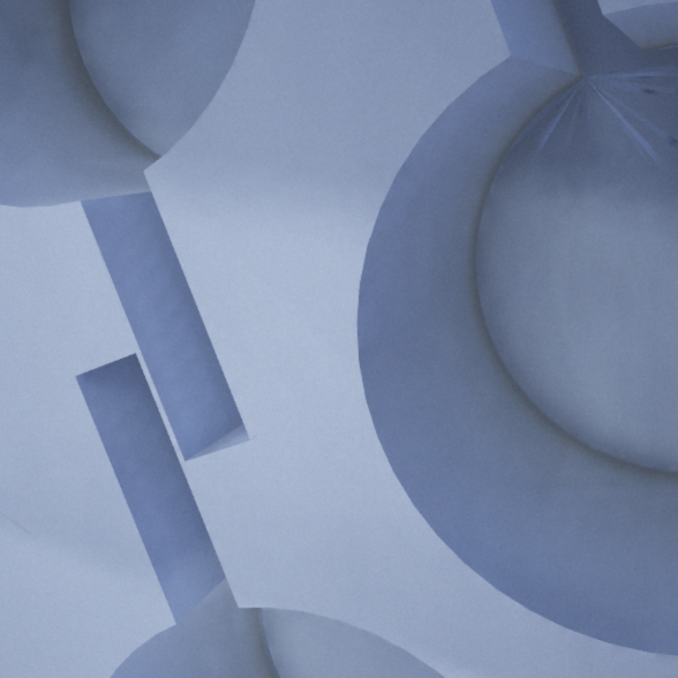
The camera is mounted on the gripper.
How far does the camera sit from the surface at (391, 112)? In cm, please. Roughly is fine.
9 cm
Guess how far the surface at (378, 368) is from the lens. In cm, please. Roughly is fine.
10 cm
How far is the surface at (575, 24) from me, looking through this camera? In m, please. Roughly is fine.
0.13 m
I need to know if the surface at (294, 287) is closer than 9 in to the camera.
Yes
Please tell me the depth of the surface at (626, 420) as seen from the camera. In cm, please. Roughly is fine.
14 cm
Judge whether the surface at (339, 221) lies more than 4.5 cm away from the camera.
Yes
